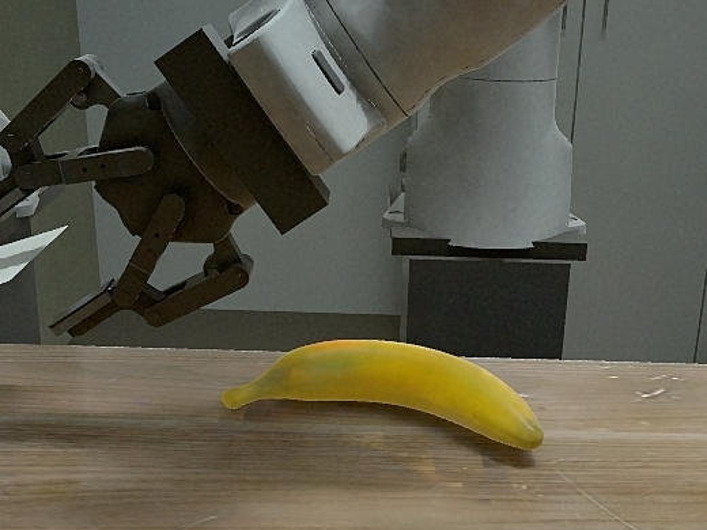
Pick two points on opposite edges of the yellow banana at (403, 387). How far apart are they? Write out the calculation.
Real size ~ 14.7 cm
Endpoints: (268, 369), (528, 405)
Size in the image = sqrt((528 - 268)**2 + (405 - 369)**2) = 262 px
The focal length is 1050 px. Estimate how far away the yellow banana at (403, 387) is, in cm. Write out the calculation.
Distance from the camera = focal length * real size / size in the image = 1050 * 14.7 / 262 = 58.9 cm
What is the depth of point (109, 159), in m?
0.51
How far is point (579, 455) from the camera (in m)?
0.55
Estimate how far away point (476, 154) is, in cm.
88.6
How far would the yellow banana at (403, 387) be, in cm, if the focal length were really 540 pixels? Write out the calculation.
Distance from the camera = focal length * real size / size in the image = 540 * 14.7 / 262 = 30.3 cm
